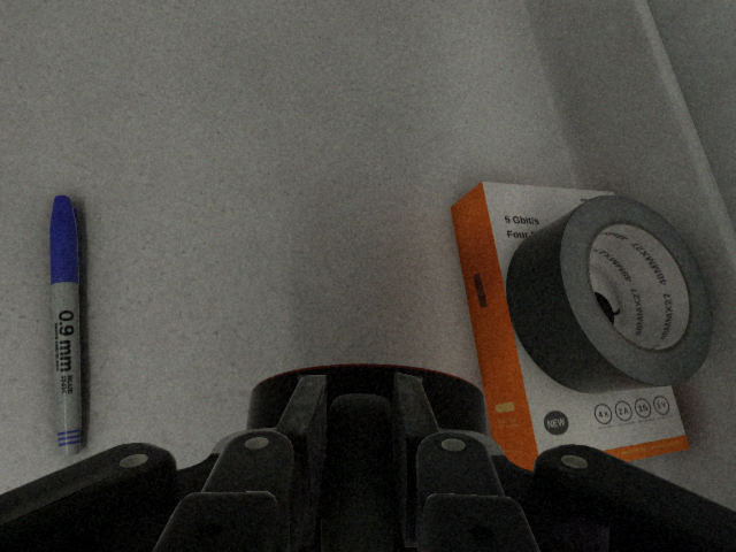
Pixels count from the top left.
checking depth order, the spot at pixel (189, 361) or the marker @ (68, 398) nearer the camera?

The marker @ (68, 398)

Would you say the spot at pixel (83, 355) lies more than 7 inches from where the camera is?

Yes

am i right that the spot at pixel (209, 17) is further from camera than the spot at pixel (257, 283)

Yes

